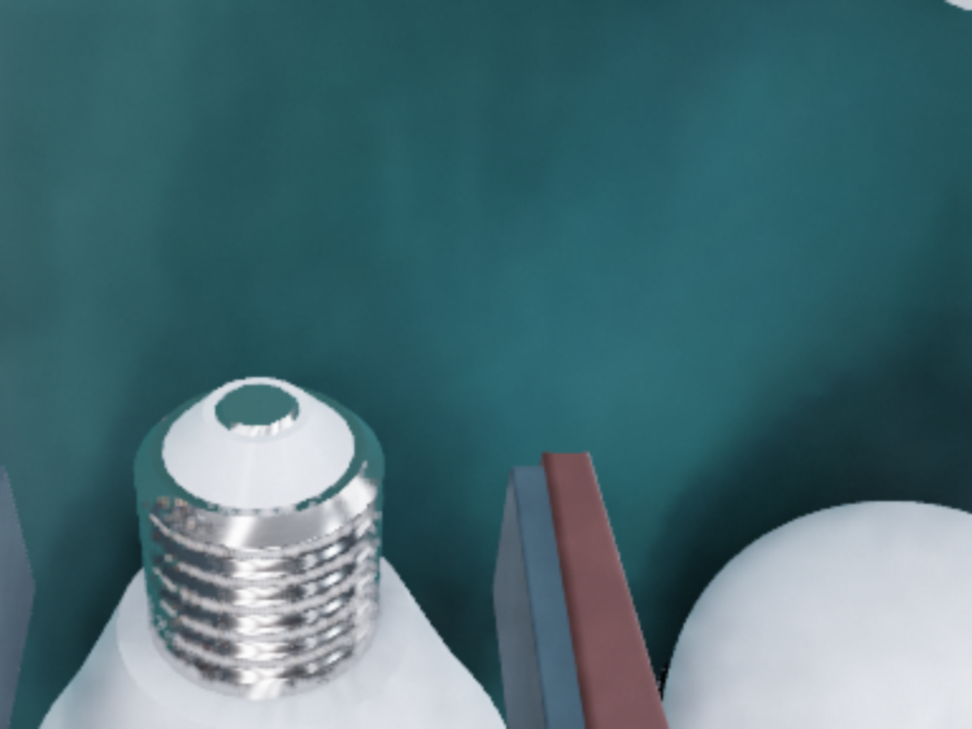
Does the end effector need a leftward or rightward shift to align with pixel (735, 29)?
right
Relative to where the hand is now, is pixel (26, 84) left or right?
left
Are my fingertips within 2.7 in of pixel (877, 558)?
No
